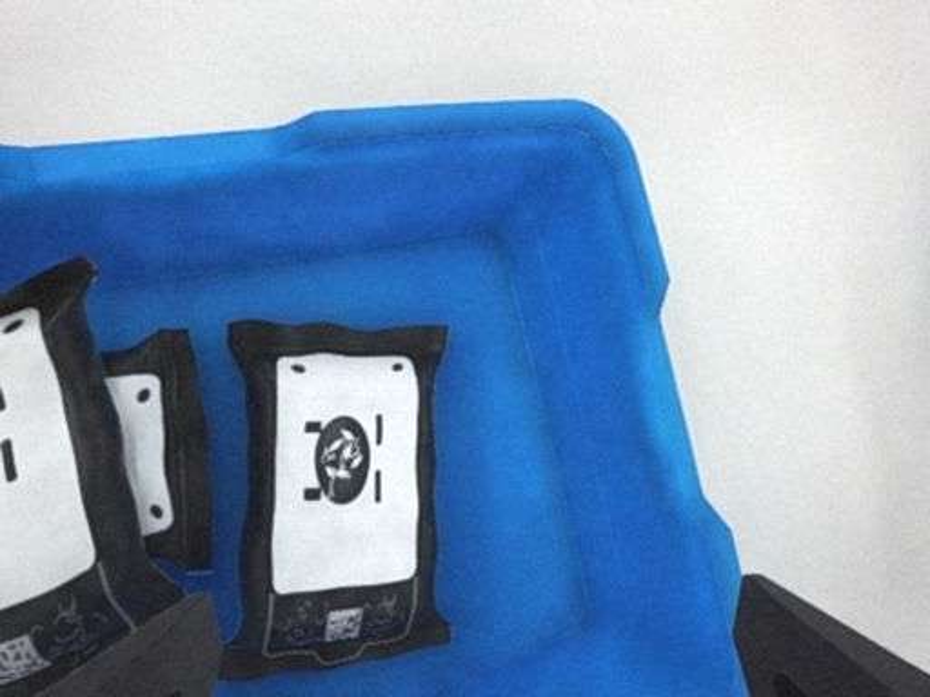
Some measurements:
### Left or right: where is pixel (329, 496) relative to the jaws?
For pixel (329, 496), it's left.

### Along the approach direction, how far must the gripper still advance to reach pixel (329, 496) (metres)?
0.109 metres forward.

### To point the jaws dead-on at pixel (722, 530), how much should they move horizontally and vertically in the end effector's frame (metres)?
Aligning the claw with pixel (722, 530) in the end effector's frame takes 0.090 metres to the right and 0.065 metres down.

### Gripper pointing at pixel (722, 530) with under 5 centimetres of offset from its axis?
No.

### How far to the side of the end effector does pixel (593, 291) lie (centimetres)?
Close to 4.7 centimetres to the right.

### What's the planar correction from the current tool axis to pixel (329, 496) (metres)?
It's 0.052 metres to the left and 0.053 metres down.

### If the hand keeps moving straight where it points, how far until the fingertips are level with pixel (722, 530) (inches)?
4.2 inches ahead.

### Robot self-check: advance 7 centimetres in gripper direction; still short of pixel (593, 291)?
Yes.

